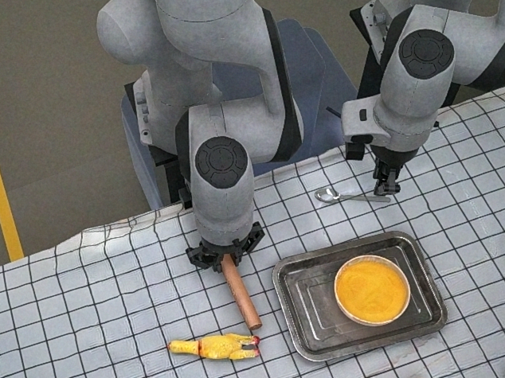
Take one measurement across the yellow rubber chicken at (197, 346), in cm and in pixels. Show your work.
Actual size: about 12.2 cm
Opposite edges: (167, 346), (241, 346)
Apparent size = 241 - 167 = 74 px
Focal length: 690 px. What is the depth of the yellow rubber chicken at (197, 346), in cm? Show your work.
Depth = focal length * actual size / apparent size = 690 * 12.2 / 74 = 113.8 cm
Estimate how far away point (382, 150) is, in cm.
105.8
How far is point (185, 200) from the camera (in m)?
1.081
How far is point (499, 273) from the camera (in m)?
1.163
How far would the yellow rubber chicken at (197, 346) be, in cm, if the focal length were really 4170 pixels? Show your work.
Depth = focal length * actual size / apparent size = 4170 * 12.2 / 74 = 687.5 cm
